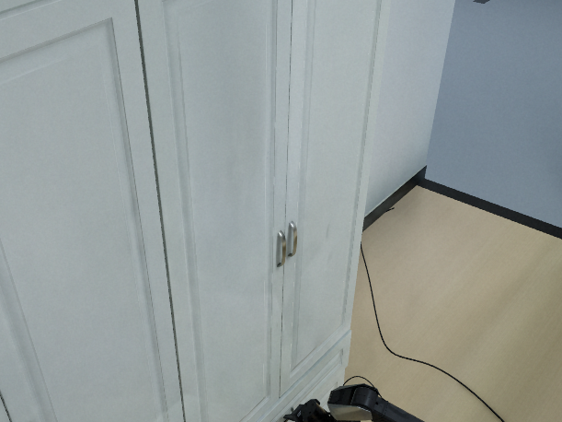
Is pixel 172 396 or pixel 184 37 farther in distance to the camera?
pixel 172 396

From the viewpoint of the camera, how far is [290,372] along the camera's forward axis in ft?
6.675

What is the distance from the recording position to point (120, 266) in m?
1.196

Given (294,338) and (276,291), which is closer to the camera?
(276,291)

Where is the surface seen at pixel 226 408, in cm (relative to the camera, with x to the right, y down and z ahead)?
(-14.8, 54.0, 176.2)

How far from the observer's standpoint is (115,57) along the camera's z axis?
1.020m

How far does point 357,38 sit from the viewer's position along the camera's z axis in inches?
62.67

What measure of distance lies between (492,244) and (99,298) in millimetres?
2664

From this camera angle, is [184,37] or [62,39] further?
[184,37]

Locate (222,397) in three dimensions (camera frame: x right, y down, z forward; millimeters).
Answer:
(-156, 496, 1716)

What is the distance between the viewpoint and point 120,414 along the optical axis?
4.475ft

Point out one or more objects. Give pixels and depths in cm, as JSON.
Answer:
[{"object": "cabinet drawer", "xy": [320, 369], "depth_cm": 219.1}]

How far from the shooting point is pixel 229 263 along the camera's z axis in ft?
4.914

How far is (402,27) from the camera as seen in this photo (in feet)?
9.949

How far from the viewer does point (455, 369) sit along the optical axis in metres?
2.743

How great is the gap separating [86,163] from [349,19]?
763mm

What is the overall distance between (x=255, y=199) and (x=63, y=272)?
1.718 feet

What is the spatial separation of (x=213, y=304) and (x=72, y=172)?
58.3 centimetres
